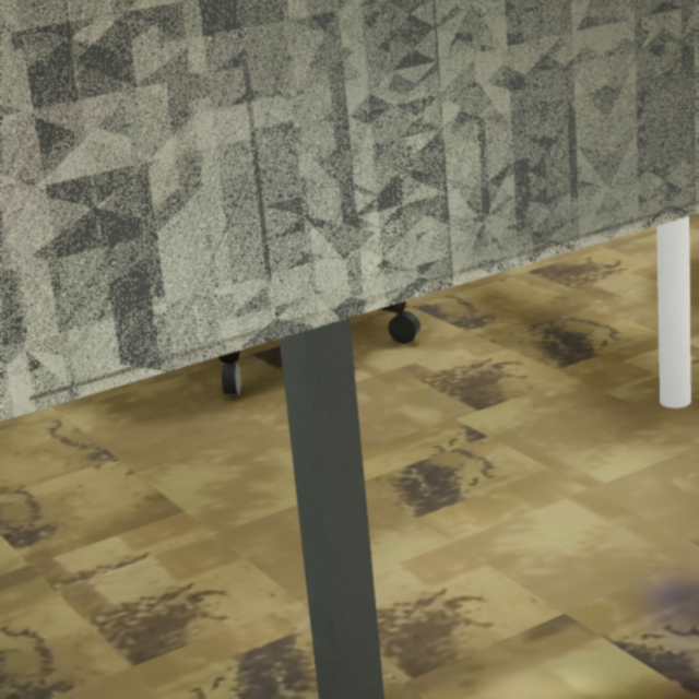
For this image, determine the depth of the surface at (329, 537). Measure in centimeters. 132 centimeters.
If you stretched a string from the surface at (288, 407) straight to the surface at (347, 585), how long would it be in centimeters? 16 centimeters.
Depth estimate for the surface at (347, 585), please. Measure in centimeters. 134 centimeters.
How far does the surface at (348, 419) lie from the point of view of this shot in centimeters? 129 centimeters.
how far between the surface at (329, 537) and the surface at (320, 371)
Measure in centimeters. 14 centimeters.
